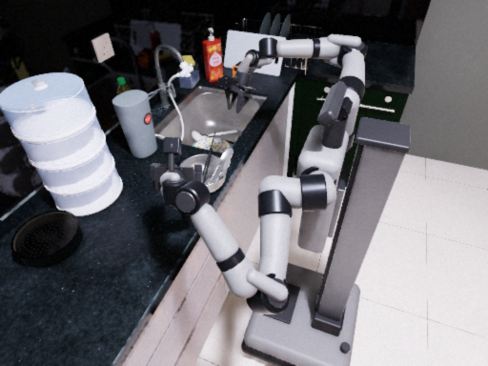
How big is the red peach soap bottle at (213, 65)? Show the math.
Physical span ~ 21.5 cm
Endpoints: (211, 41), (215, 80)
Apparent span = sqrt((215 - 211)**2 + (80 - 41)**2) = 39 px
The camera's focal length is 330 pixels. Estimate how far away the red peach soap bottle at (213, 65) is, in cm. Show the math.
Distance = focal length * physical span / apparent span = 330 * 21.5 / 39 = 181.9 cm
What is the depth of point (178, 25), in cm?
175.1
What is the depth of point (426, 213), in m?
2.263
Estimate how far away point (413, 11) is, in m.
2.090
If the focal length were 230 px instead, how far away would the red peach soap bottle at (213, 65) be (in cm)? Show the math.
Distance = focal length * physical span / apparent span = 230 * 21.5 / 39 = 126.8 cm
